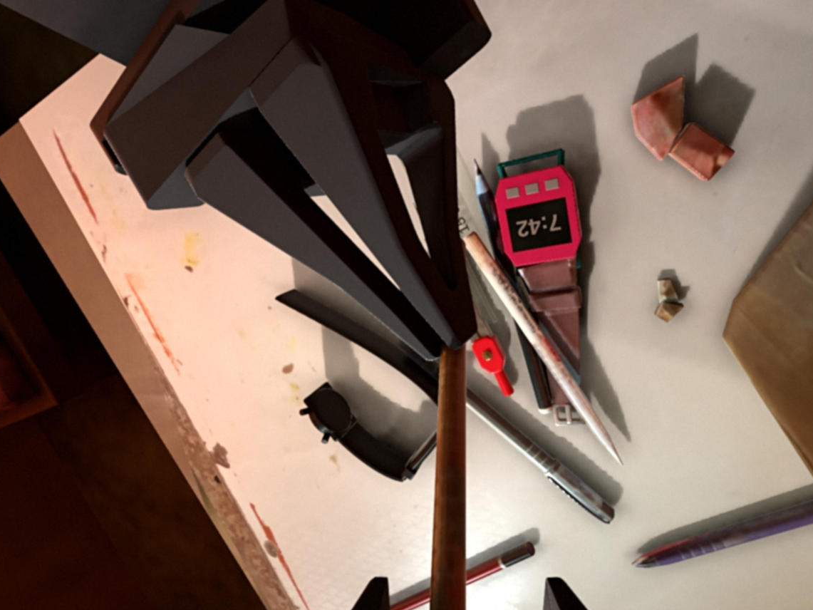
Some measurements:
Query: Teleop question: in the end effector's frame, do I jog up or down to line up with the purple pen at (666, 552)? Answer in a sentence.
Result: In the gripper frame, pointing straight at the purple pen at (666, 552) requires the gripper to move down.
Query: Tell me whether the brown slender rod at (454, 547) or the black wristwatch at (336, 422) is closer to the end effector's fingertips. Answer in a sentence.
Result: When the brown slender rod at (454, 547) and the black wristwatch at (336, 422) are compared by distance to the fingertips, the closer is the brown slender rod.
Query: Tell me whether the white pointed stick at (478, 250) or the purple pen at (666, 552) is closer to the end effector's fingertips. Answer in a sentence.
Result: When the white pointed stick at (478, 250) and the purple pen at (666, 552) are compared by distance to the fingertips, the closer is the white pointed stick.
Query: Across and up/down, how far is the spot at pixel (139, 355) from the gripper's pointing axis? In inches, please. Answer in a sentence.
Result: Aligning the claw with the spot at pixel (139, 355) in the end effector's frame takes 9.2 inches to the left and 2.2 inches down.
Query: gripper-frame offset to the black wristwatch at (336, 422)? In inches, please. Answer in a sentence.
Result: The TCP reaches the black wristwatch at (336, 422) after a tool-frame translation of 2.8 inches to the left, 2.7 inches down and 7.1 inches forward.
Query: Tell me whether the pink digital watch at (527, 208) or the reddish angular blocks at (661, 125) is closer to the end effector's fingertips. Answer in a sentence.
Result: When the pink digital watch at (527, 208) and the reddish angular blocks at (661, 125) are compared by distance to the fingertips, the closer is the pink digital watch.
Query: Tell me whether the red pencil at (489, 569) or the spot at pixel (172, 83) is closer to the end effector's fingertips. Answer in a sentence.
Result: When the red pencil at (489, 569) and the spot at pixel (172, 83) are compared by distance to the fingertips, the closer is the spot at pixel (172, 83).
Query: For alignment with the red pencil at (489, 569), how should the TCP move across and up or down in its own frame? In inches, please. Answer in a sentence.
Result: The sideways and vertical offset from the gripper's axis to the red pencil at (489, 569) is 0.9 inches to the right and 6.5 inches down.
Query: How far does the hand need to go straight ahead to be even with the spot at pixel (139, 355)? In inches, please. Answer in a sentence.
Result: For the fingertips to be even with the spot at pixel (139, 355), the arm must advance 10.0 inches.
